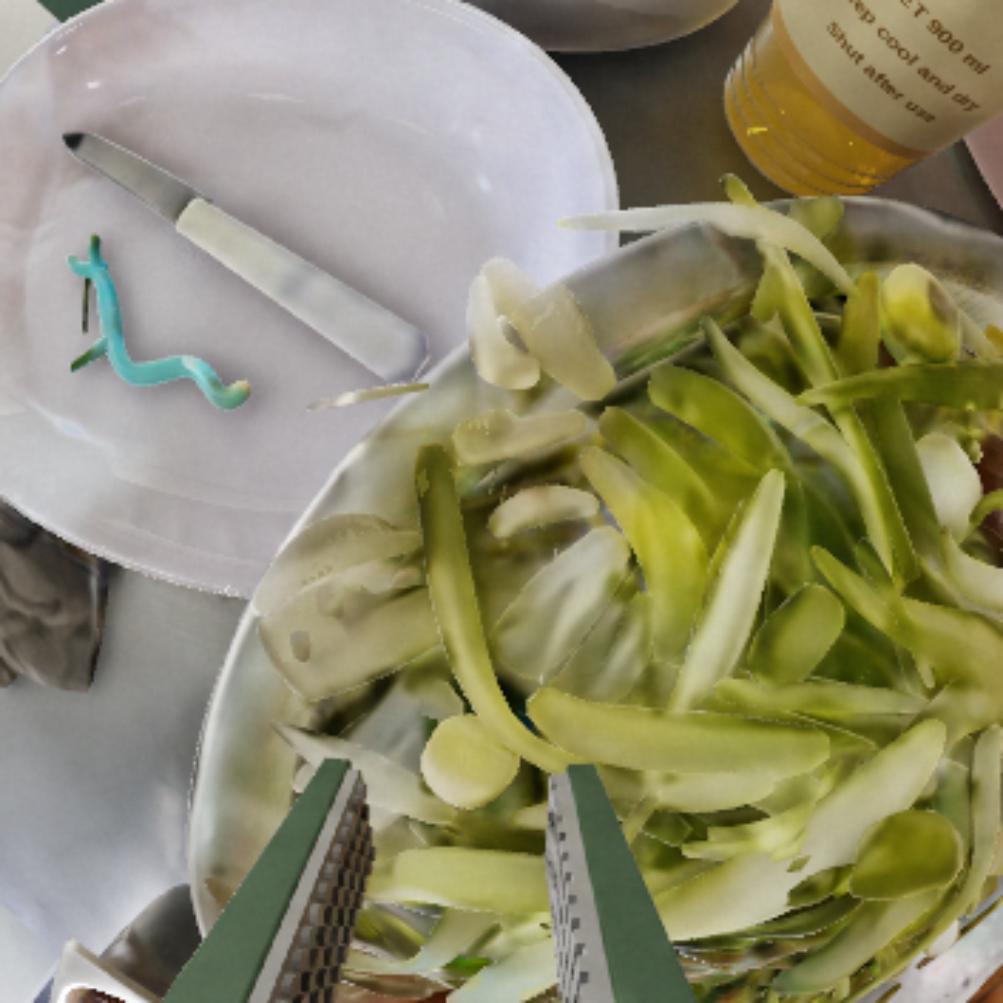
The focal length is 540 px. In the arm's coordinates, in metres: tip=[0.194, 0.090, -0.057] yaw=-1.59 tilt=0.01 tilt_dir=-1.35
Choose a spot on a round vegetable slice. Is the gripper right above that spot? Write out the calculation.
Round vegetable slice: at (458, 754)
Where the gripper would land: (461, 788)
Gap right in the picture ≈ -0.001 m
Gap up in the picture ≈ 0.007 m
Picture right, in the arm's axes = (cos(yaw), sin(yaw)) = (cos(-1.59), sin(-1.59)) = (-0.019, -1.000)
Picture up, in the arm's axes = (-sin(yaw), cos(yaw)) = (1.000, -0.019)
Move = gap right * picture right + gap up * picture up = -0.001 * (-0.019, -1.000) + 0.007 * (1.000, -0.019) = (0.007, 0.001) m
New position = tip + move = (0.194, 0.090) + (0.007, 0.001) = (0.201, 0.091) m
Length of the move = sqrt(0.007^2 + 0.001^2) = 0.007 m
Lined up (within 0.02 m)? 0.007 < 0.02, so yes
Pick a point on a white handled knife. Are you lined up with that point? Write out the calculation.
White handled knife: at (379, 353)
Where the gripper would land: (461, 788)
Gap right in the picture ≈ -0.035 m
Gap up in the picture ≈ 0.094 m
Picture right, in the arm's axes = (cos(yaw), sin(yaw)) = (cos(-1.59), sin(-1.59)) = (-0.019, -1.000)
Picture up, in the arm's axes = (-sin(yaw), cos(yaw)) = (1.000, -0.019)
Move = gap right * picture right + gap up * picture up = -0.035 * (-0.019, -1.000) + 0.094 * (1.000, -0.019) = (0.095, 0.033) m
New position = tip + move = (0.194, 0.090) + (0.095, 0.033) = (0.289, 0.123) m
Length of the move = sqrt(0.095^2 + 0.033^2) = 0.101 m
Lined up (within 0.02 m)? 0.101 >= 0.02, so no
